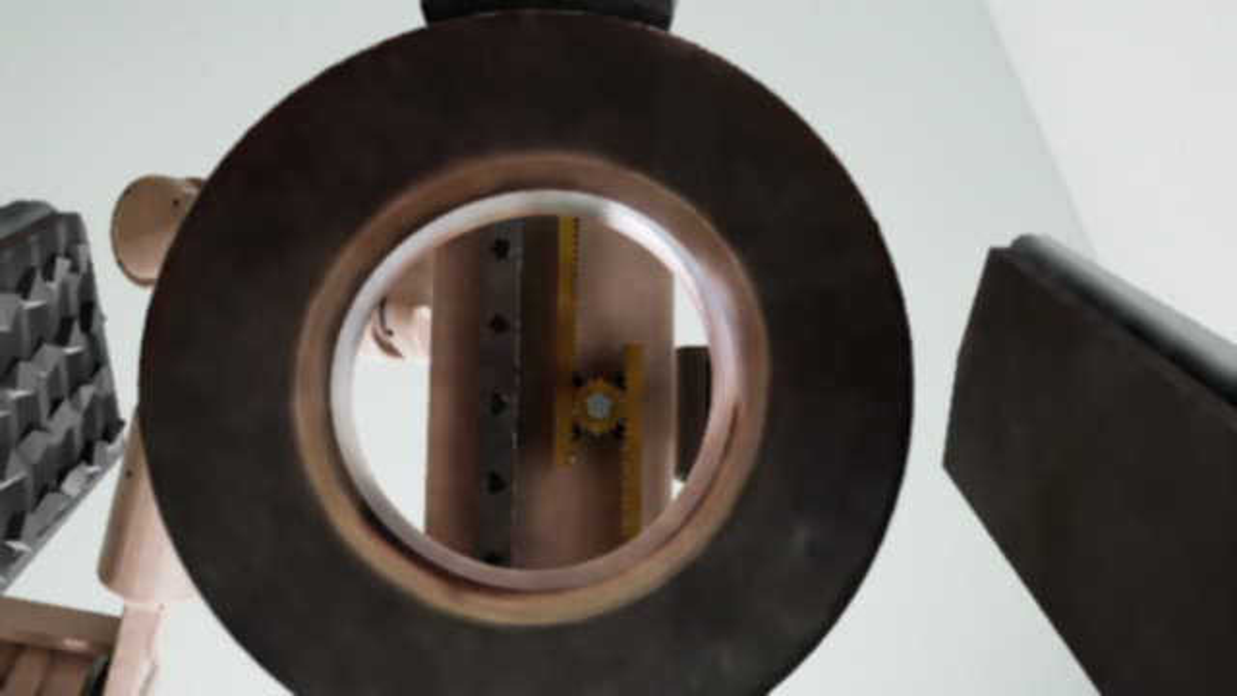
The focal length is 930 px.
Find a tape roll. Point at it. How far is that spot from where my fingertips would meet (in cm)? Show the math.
Where the fingertips would meet: at (547, 348), depth ≈ 9.1 cm
Tape roll: at (567, 99), depth ≈ 8.6 cm
Forward = object depth - fingertip depth = 8.6 - 9.1 = -0.5 cm
Right of the fingertips ≈ 0.2 cm
Down from the fingertips ≈ -2.3 cm
Total distance = sqrt(forward^2 + right^2 + down^2) = sqrt((-0.5)^2 + 0.2^2 + (-2.3)^2) = 2.4 cm
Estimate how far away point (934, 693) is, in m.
1.280
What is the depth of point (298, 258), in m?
0.082
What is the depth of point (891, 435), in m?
0.087
